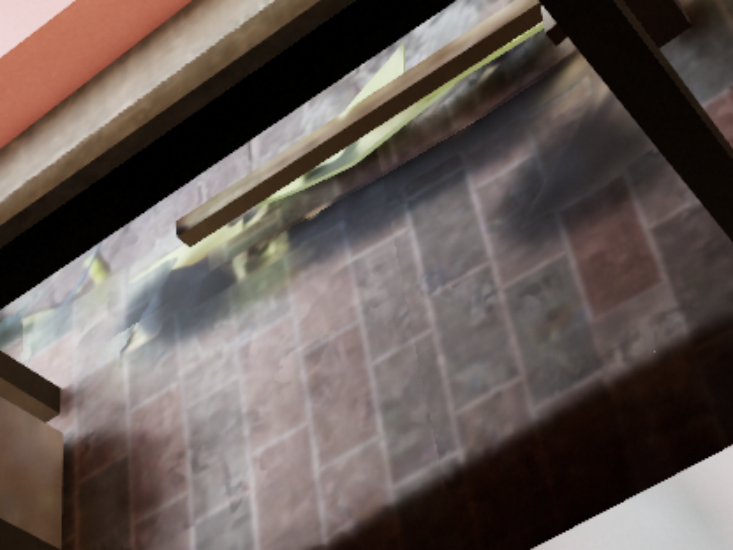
[request] Please verify whether the lens is less than 10 feet from pixel (462, 485).
[reply] yes
[request] whether pixel (53, 171) is farther from the viewer than pixel (347, 115)
[reply] no
[request] What's the distance between pixel (347, 115) and pixel (85, 87)? Tell me briefly.
[reply] Around 2.9 feet.
[request] Which of these is closer to the viewer: pixel (363, 196) or pixel (615, 11)? Tell me briefly.
[reply] Pixel (615, 11).
[request] closer one? pixel (85, 87) / pixel (603, 342)
Tell me briefly.
[reply] Pixel (85, 87).
